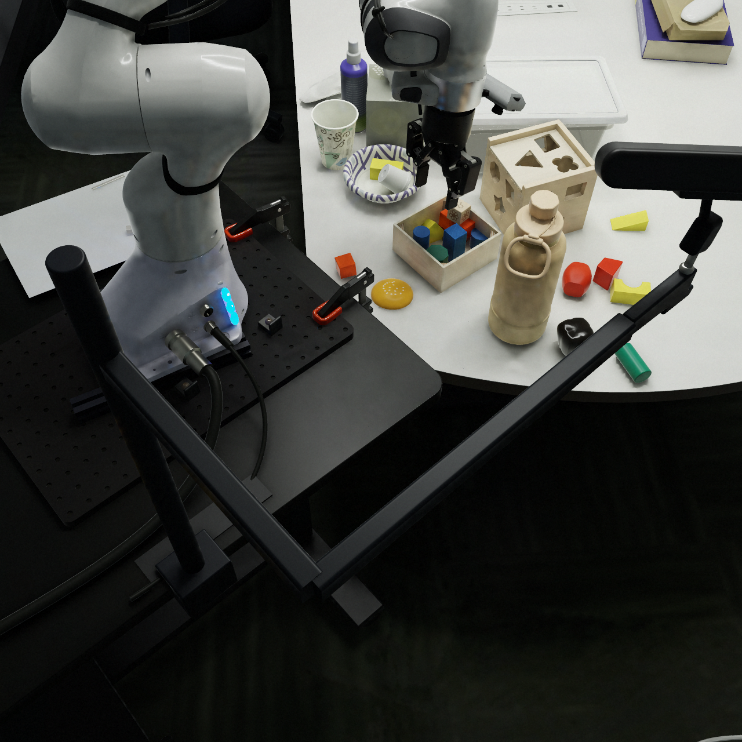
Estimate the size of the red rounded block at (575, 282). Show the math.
True span: about 5.8 cm
Endpoints: (572, 296), (580, 262)
Span in the image = sqrt((580 - 572)^2 + (296 - 262)^2) = 35 px
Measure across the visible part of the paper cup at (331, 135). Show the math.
True span: about 7.3 cm
Endpoints: (317, 139), (355, 129)
Span in the image = sqrt((355 - 317)^2 + (139 - 129)^2) = 39 px
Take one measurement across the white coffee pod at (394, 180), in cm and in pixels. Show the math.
True span: about 5.9 cm
Endpoints: (379, 174), (408, 185)
Span in the image = sqrt((408 - 379)^2 + (185 - 174)^2) = 31 px
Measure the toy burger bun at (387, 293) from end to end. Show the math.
True span: about 7.1 cm
Endpoints: (371, 293), (413, 293)
Span in the image = 413 - 371 = 42 px
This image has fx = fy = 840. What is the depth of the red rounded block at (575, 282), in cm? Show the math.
Distance = focal length * true span / span in the image = 840 * 5.8 / 35 = 139.2 cm
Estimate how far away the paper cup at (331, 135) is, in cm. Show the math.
Distance = focal length * true span / span in the image = 840 * 7.3 / 39 = 157.2 cm
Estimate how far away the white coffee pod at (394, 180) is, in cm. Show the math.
Distance = focal length * true span / span in the image = 840 * 5.9 / 31 = 159.9 cm
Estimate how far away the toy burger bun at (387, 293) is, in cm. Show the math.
Distance = focal length * true span / span in the image = 840 * 7.1 / 42 = 142.0 cm
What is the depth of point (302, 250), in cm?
250.9
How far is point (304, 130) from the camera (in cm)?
167.4
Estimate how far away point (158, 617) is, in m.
1.714
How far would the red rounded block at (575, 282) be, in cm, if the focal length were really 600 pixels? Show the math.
Distance = focal length * true span / span in the image = 600 * 5.8 / 35 = 99.4 cm
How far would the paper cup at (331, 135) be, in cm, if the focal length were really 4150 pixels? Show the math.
Distance = focal length * true span / span in the image = 4150 * 7.3 / 39 = 776.8 cm
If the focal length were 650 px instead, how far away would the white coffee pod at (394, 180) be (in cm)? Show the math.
Distance = focal length * true span / span in the image = 650 * 5.9 / 31 = 123.7 cm
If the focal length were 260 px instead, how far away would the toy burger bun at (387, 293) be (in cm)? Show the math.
Distance = focal length * true span / span in the image = 260 * 7.1 / 42 = 44.0 cm
